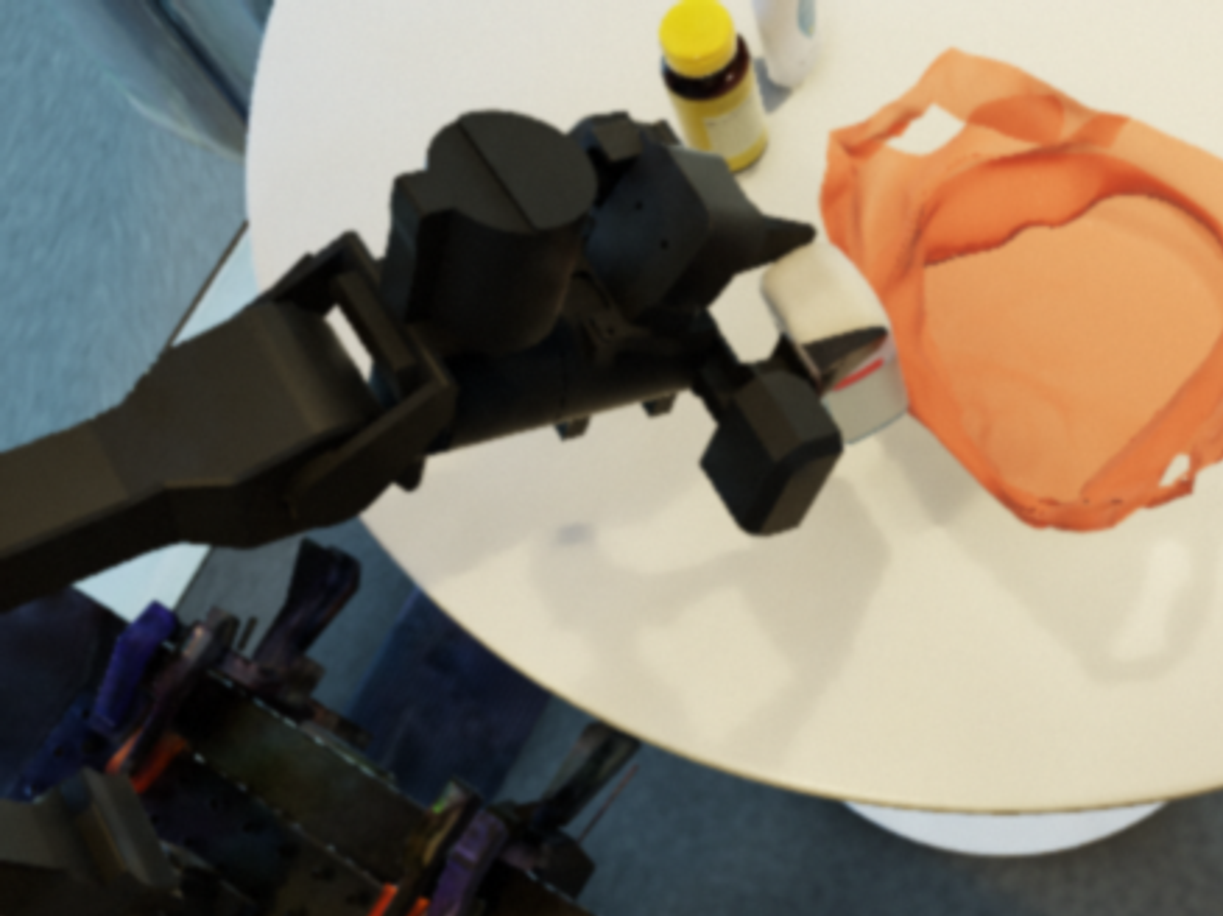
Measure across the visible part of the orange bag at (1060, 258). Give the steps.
Physical span ≈ 23.9 cm
Edge pixels: (966, 53), (1171, 499)
Span in pixels = √((1171 - 966)² + (499 - 53)²) = 491 px
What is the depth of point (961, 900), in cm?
184.1
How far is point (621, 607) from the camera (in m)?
0.890
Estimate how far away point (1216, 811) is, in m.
1.824
